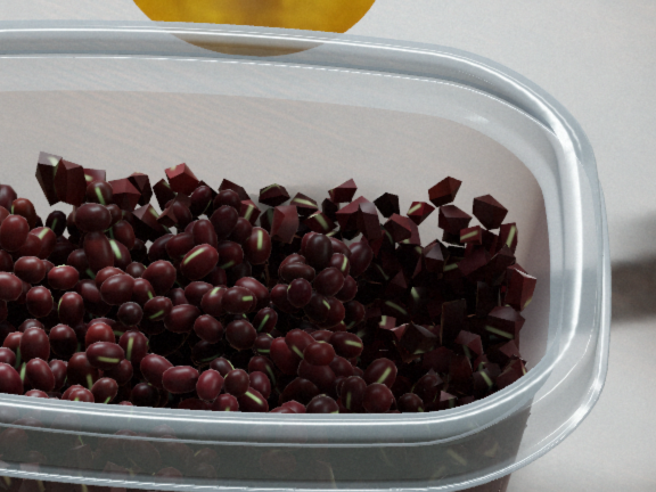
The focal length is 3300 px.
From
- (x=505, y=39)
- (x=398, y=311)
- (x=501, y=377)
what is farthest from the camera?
(x=505, y=39)

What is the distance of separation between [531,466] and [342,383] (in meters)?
0.06

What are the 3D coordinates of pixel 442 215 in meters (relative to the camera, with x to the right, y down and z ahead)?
(0.024, -0.006, 0.698)

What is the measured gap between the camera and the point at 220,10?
711 millimetres

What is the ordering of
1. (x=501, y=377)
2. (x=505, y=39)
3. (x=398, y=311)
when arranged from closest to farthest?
(x=501, y=377) → (x=398, y=311) → (x=505, y=39)

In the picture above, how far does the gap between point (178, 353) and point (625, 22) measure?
0.564 feet

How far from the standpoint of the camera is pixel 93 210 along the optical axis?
694 mm

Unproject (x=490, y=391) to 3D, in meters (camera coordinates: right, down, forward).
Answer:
(0.033, 0.029, 0.667)

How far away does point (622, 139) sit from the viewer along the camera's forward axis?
2.581ft

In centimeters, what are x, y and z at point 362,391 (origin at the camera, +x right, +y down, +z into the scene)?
(0.7, 2.9, 66.7)

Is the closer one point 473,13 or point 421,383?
point 421,383

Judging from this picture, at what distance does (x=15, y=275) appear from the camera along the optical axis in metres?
0.69

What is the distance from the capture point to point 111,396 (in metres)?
0.67

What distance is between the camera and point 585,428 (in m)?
0.72

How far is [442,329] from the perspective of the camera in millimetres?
689

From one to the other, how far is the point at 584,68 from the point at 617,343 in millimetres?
92

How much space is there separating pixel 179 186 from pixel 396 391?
6.5cm

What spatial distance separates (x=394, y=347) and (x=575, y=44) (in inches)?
5.41

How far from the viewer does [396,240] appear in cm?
70.3

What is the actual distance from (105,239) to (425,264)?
69 millimetres

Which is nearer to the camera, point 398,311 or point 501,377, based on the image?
point 501,377

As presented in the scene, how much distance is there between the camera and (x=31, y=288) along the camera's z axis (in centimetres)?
69.0

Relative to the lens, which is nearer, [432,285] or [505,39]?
[432,285]
